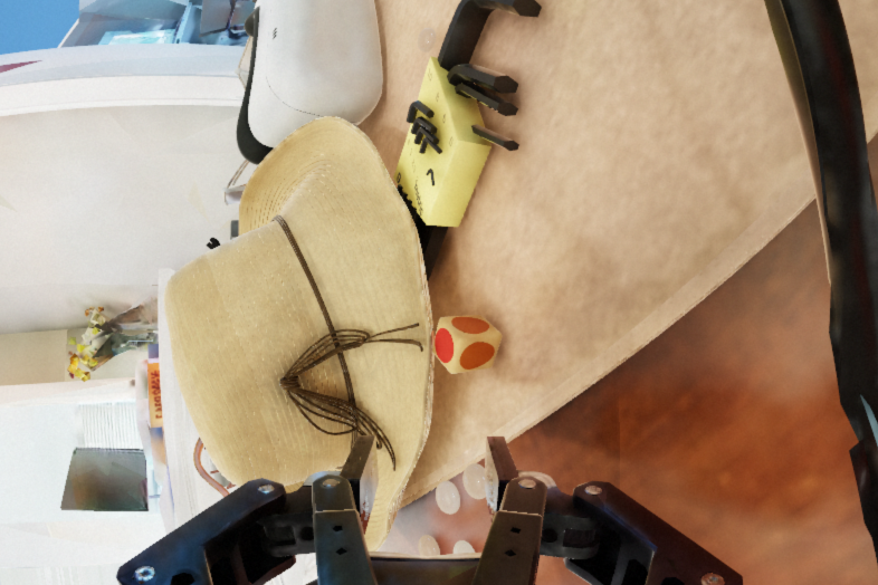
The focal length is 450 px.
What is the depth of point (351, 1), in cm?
27.9
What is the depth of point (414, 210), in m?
0.224
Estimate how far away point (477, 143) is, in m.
0.195
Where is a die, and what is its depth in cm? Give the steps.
Position in the image: (477, 347)
Opposite edges: (465, 316), (469, 371)
Size in the image = sqrt((469 - 465)^2 + (371 - 316)^2) = 55 px
Actual size: about 2.6 cm
Distance = focal length * actual size / size in the image = 450 * 2.6 / 55 = 21.3 cm
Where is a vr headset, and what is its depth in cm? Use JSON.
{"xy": [303, 8], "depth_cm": 24.6}
